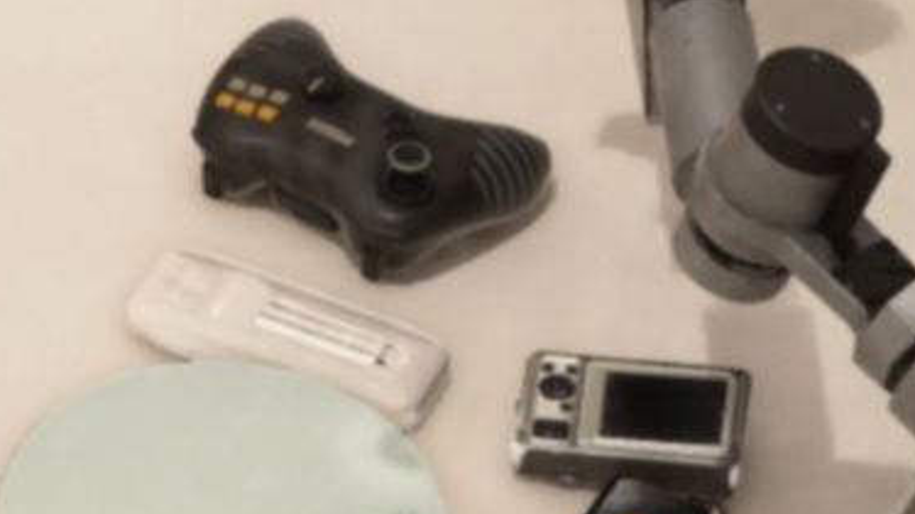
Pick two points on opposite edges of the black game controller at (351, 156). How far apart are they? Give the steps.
Real span ≈ 13.9 cm
Opposite edges: (208, 85), (486, 224)
Apparent span = √((486 - 208)² + (224 - 85)²) = 311 px
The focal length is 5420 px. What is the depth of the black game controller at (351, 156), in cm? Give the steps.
Distance = focal length × real span / apparent span = 5420 × 13.9 / 311 = 242.2 cm
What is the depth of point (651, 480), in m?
2.284
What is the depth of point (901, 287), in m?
2.114
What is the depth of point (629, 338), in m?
2.361
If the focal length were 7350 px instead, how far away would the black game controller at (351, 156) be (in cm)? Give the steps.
Distance = focal length × real span / apparent span = 7350 × 13.9 / 311 = 328.5 cm
